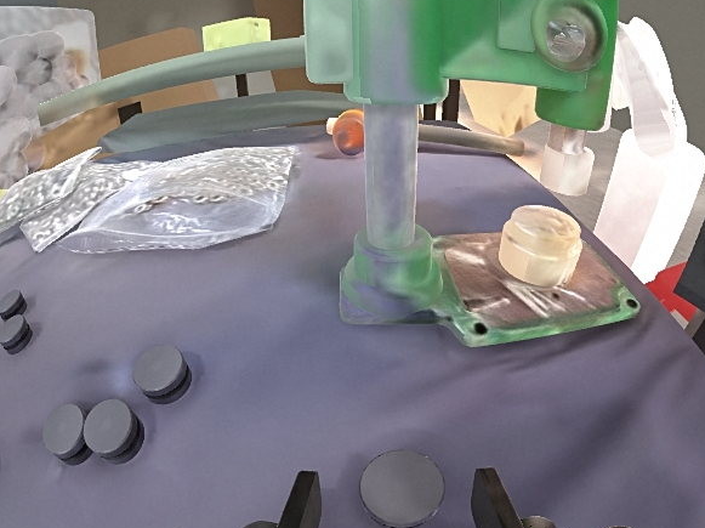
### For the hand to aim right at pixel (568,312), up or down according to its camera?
Up

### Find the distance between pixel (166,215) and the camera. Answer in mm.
298 millimeters

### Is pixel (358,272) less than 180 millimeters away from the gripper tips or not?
Yes

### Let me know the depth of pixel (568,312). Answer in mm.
196 millimeters

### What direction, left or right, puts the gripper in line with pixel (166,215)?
Left

